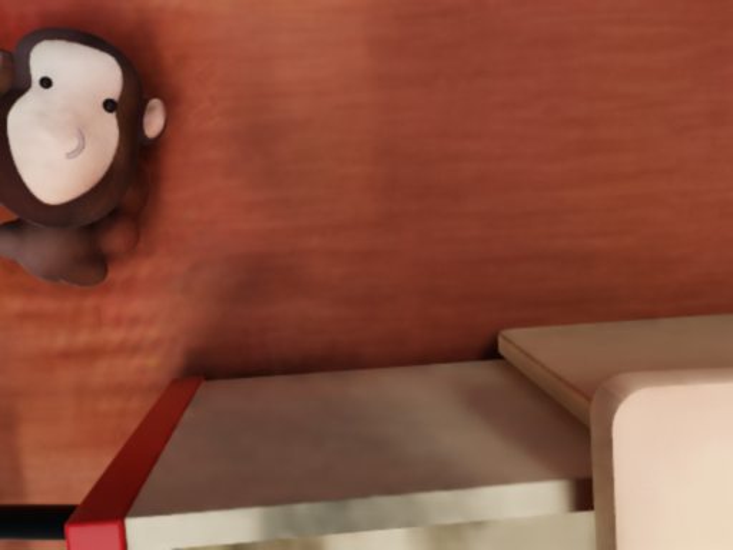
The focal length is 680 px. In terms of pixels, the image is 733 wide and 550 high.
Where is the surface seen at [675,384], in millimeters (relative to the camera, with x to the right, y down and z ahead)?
(45, 16, 100)

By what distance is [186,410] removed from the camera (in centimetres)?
16.3

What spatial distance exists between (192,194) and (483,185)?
0.081m

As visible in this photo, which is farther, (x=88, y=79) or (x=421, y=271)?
(x=421, y=271)

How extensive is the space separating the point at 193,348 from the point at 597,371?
4.26 inches

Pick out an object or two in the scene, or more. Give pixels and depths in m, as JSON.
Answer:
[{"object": "brown toy monkey", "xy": [85, 214], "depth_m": 0.161}]

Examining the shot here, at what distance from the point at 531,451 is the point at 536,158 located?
9.6 cm

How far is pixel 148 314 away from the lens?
7.51 inches

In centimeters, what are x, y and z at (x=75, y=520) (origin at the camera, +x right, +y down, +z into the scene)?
(-4.6, 3.9, 10.8)

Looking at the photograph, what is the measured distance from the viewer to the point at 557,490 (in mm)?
115

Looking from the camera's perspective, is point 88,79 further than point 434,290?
No

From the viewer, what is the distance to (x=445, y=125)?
0.192 metres

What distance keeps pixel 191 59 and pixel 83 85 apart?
1.35 inches

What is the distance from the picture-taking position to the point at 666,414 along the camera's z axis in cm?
10.0

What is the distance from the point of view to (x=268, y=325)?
19.4 cm

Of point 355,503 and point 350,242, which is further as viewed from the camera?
point 350,242

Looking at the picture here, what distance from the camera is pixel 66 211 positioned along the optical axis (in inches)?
6.21

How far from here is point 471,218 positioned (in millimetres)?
195
